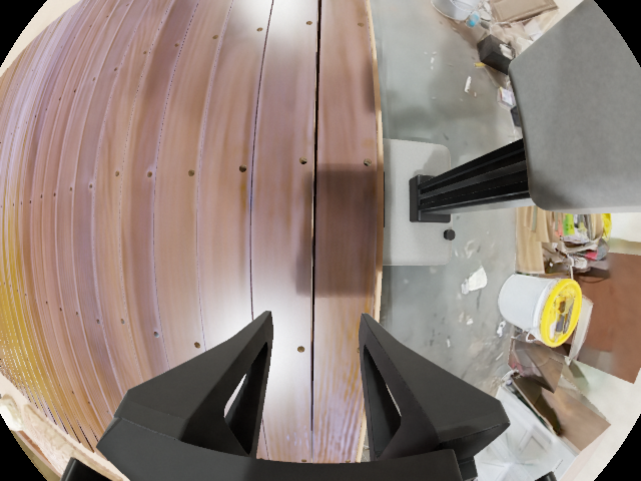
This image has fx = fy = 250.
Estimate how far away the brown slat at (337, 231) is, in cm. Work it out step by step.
Actual size ≈ 3.9 cm
Opposite edges: (315, 231), (376, 232)
Apparent size = √((376 − 315)² + (232 − 231)²) = 61 px
Depth = focal length × actual size ÷ apparent size = 250 × 3.9 ÷ 61 = 16.0 cm
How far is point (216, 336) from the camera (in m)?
0.163
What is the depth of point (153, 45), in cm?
15.2
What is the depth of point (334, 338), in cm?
16.3
